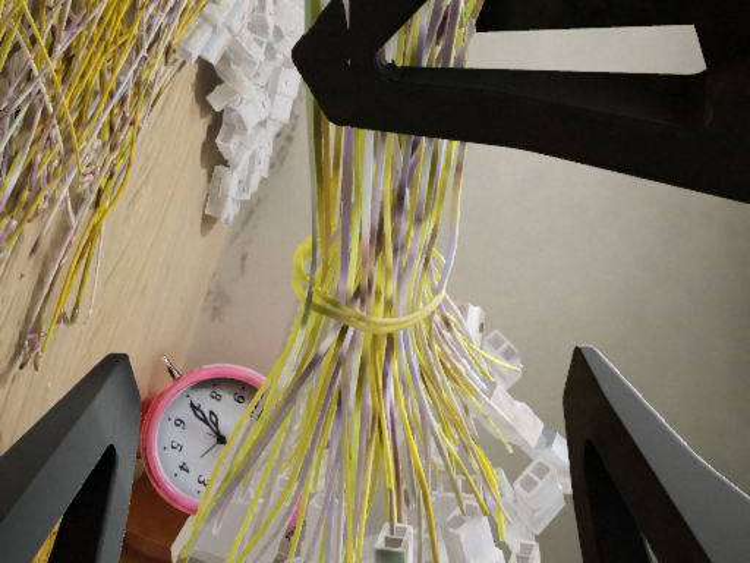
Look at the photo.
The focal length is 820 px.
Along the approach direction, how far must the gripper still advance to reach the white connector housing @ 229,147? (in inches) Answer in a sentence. Along the tool axis, the white connector housing @ 229,147 sits beyond the tool tip by 10.3 inches.
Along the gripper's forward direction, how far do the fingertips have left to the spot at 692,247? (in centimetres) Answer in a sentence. Only counting the approach direction, the spot at 692,247 is forward of the fingertip plane by 29.1 centimetres.
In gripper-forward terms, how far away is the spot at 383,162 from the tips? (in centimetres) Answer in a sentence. Projected onto the approach axis, the distance from the fingertips to the spot at 383,162 comes to 2.5 centimetres.
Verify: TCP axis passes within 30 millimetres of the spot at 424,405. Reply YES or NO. NO
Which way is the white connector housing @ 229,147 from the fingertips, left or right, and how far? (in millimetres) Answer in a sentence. To line the gripper up with the white connector housing @ 229,147, it needs to move 70 millimetres to the left.
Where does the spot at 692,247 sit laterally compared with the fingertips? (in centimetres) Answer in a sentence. Measured left/right from the fingertips, the spot at 692,247 sits 19.9 centimetres to the right.
